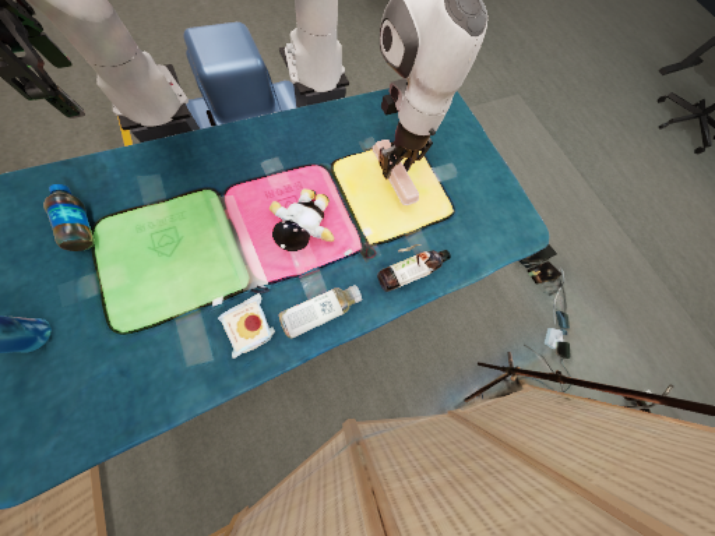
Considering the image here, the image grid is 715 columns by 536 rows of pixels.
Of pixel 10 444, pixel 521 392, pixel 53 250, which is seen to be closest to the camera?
pixel 10 444

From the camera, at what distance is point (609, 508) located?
0.532 m

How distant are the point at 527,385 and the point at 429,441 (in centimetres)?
77.9

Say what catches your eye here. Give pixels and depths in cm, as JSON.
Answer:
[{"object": "clear bottle", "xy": [291, 320], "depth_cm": 49.7}, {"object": "green mat", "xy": [138, 277], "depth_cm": 53.6}, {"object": "pink case", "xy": [407, 194], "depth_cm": 60.6}, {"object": "cola bottle", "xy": [74, 224], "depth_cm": 51.0}]

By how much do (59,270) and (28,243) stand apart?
99 millimetres

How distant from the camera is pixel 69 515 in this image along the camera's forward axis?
81.8cm

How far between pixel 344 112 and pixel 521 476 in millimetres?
1194

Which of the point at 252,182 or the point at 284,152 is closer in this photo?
the point at 252,182

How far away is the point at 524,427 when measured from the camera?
927 millimetres

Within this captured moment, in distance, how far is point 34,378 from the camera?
1.518ft

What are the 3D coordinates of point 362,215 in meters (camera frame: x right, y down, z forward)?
(0.014, -0.145, 0.654)

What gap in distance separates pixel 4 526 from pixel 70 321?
0.762m

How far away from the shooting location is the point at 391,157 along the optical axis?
576mm

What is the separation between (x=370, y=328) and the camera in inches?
22.53

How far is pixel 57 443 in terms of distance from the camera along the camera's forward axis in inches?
17.32

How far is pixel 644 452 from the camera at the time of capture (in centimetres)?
66.5

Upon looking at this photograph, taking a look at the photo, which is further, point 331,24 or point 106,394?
point 331,24

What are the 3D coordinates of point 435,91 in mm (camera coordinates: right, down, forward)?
(128, -293, 391)
